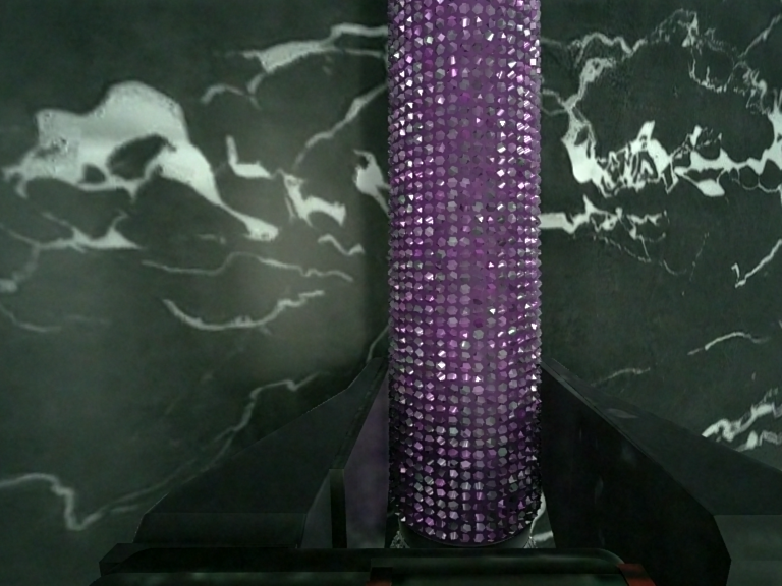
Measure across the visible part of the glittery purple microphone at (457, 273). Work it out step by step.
Physical span ~ 3.6 cm
Edges: (388, 274), (540, 273)
Span in the image = sqrt((540 - 388)**2 + (274 - 273)**2) = 152 px
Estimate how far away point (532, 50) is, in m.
0.095
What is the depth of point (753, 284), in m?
0.198
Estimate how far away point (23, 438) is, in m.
0.105
